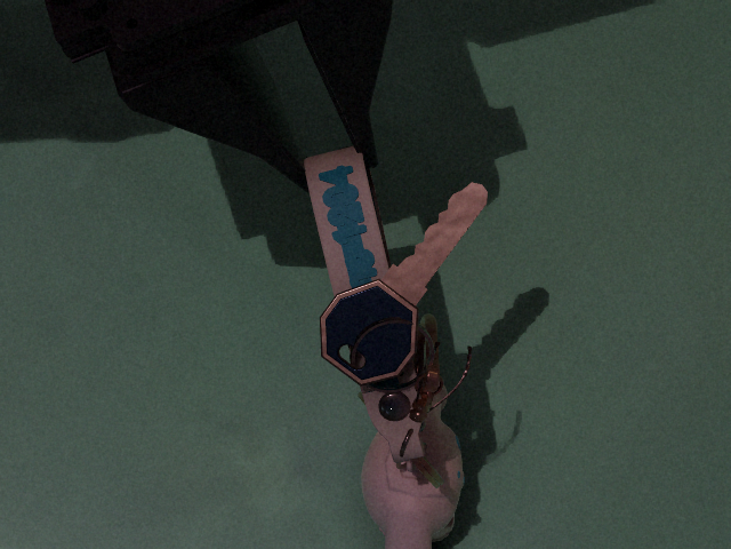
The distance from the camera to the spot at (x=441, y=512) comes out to 621 mm.
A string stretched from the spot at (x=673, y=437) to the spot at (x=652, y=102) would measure 103 mm.
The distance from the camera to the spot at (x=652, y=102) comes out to 699 mm.
